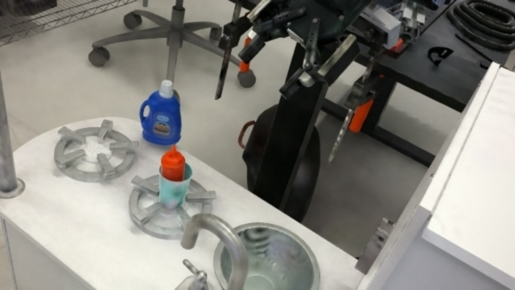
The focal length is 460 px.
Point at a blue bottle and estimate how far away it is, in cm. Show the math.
Location: (168, 131)
Edges: (140, 118), (181, 118)
Span in the image = 181 - 140 = 41 px
Actual span ≈ 7.6 cm
Distance from the camera = focal length * actual span / span in the image = 460 * 7.6 / 41 = 85.3 cm
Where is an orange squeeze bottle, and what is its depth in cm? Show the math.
Location: (171, 169)
Edges: (160, 163), (184, 163)
Span in the image = 184 - 160 = 24 px
Actual span ≈ 3.5 cm
Distance from the camera = focal length * actual span / span in the image = 460 * 3.5 / 24 = 67.1 cm
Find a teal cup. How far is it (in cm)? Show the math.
Location: (170, 192)
Edges: (159, 186), (188, 186)
Span in the image = 188 - 159 = 29 px
Actual span ≈ 4.3 cm
Distance from the camera = focal length * actual span / span in the image = 460 * 4.3 / 29 = 68.2 cm
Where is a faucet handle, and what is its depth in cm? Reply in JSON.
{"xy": [197, 281], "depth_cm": 58.0}
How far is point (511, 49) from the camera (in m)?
0.90
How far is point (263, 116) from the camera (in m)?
1.23
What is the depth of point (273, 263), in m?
0.76
